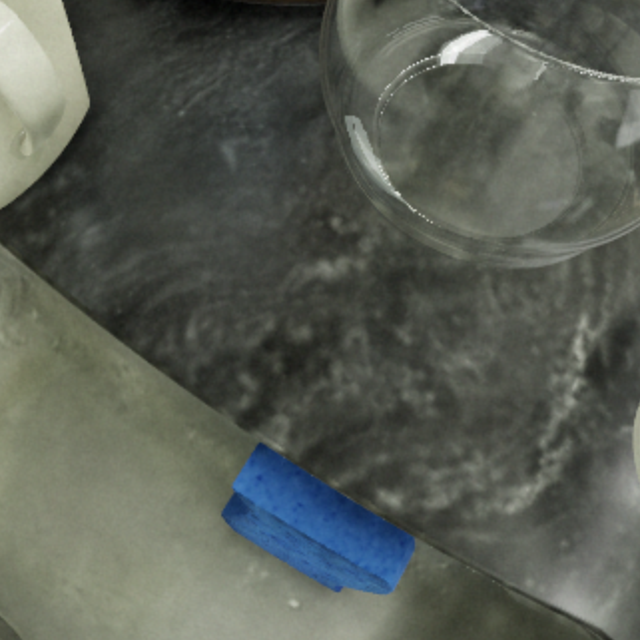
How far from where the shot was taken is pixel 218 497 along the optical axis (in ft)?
1.03

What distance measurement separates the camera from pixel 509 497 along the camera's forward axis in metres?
0.17

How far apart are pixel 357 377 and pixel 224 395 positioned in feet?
0.14

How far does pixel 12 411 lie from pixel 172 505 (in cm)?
12.0

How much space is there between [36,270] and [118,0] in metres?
0.13

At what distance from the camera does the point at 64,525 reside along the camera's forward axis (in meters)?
0.31

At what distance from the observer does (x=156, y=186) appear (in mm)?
201

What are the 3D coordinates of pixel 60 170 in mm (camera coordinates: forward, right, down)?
(204, -103, -57)

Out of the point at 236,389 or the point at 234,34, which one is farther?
the point at 234,34

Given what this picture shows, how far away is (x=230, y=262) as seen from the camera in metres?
0.19

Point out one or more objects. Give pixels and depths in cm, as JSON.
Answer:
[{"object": "clear stemless drinking glass", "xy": [553, 32], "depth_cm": 19.5}]

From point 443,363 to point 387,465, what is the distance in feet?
0.12

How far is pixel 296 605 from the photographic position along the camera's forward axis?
29.7cm

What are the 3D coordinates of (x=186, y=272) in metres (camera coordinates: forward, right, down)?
(0.193, -0.046, -0.016)

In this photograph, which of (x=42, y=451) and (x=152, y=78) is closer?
(x=152, y=78)

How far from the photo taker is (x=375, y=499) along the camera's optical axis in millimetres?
173

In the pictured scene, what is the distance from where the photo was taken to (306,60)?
215mm
